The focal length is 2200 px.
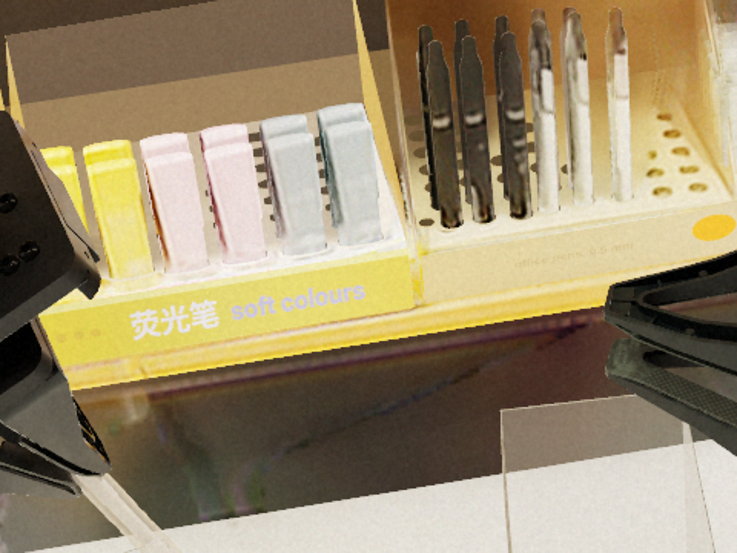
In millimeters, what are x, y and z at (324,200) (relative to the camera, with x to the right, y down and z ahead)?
(-21, -36, 1041)

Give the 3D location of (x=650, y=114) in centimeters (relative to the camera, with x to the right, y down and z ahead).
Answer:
(14.0, -8.1, 109.3)

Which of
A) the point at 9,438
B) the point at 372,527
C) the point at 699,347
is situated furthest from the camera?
the point at 372,527

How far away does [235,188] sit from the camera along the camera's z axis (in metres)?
0.981

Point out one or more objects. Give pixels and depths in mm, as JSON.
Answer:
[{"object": "marker", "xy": [177, 171], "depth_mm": 972}, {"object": "slim pen", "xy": [525, 211], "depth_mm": 1021}]

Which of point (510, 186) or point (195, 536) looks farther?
point (195, 536)

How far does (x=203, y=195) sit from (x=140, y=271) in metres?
0.070

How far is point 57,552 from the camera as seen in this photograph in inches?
42.81

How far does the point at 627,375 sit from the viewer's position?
0.709m

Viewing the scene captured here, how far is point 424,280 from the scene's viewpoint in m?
1.014

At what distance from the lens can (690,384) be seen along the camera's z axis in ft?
2.307

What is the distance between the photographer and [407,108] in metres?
1.122

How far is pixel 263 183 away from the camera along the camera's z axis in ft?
3.489

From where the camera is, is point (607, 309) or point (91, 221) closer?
point (607, 309)

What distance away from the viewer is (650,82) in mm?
1121

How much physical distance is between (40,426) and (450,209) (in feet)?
1.523

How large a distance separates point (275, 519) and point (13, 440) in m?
0.476

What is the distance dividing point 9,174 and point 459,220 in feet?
1.570
